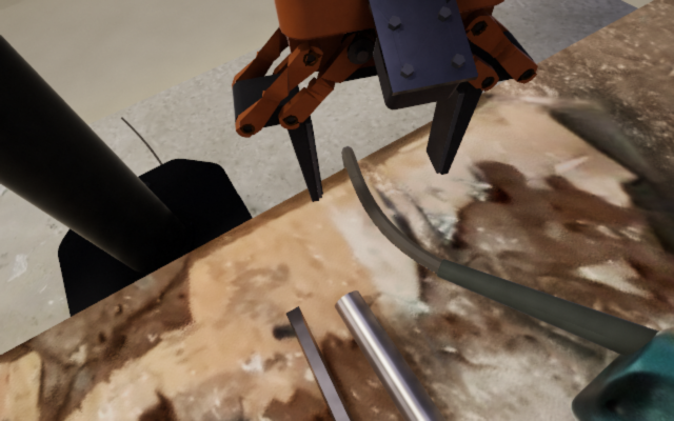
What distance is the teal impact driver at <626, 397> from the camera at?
16.8 centimetres
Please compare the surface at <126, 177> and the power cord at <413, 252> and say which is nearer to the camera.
the power cord at <413, 252>
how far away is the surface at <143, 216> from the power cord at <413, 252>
67.4 centimetres
